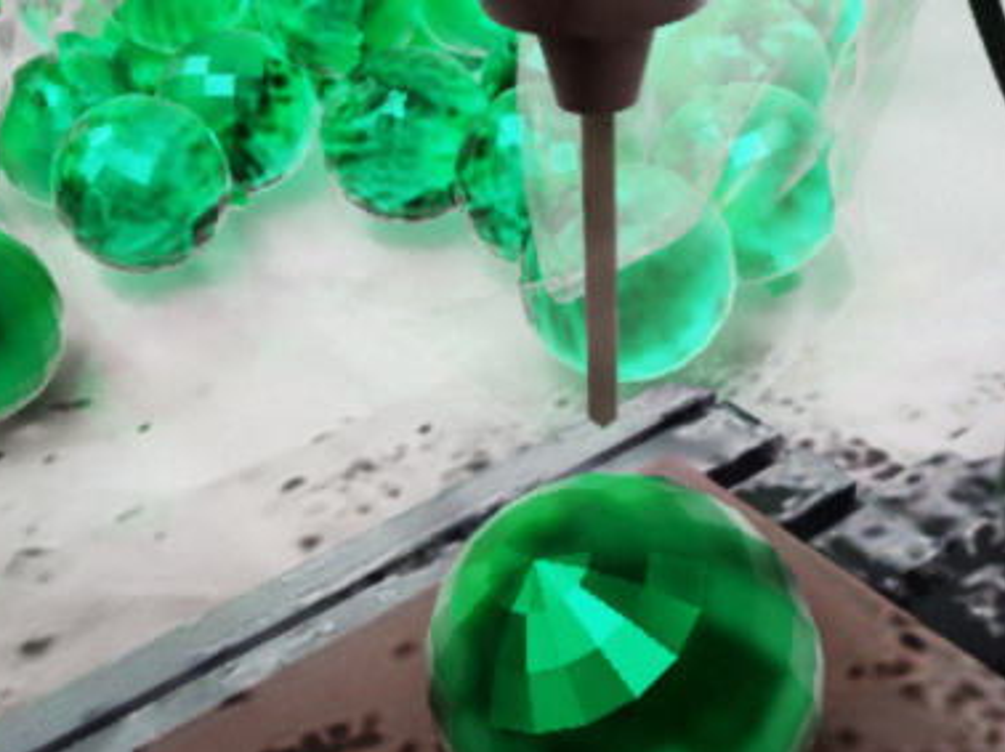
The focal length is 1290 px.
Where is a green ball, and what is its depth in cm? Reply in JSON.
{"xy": [144, 195], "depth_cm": 34.8}
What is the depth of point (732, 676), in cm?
14.6
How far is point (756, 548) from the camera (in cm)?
15.9
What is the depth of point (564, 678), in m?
0.15
